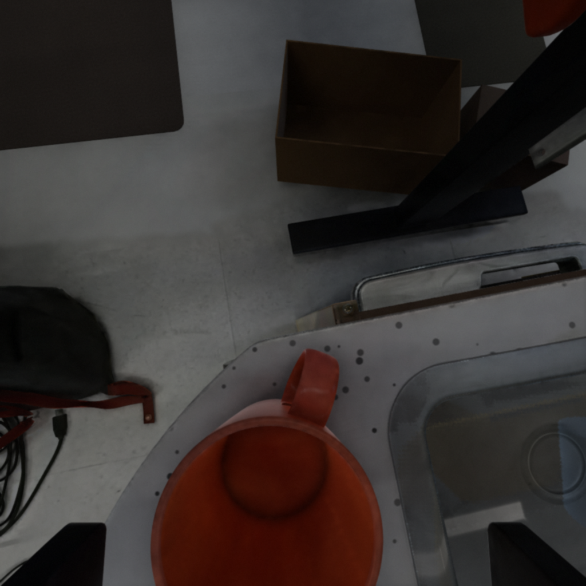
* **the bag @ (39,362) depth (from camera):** 45.6 centimetres
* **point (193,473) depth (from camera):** 8.0 centimetres
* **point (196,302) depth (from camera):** 67.6 centimetres
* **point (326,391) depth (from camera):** 7.6 centimetres
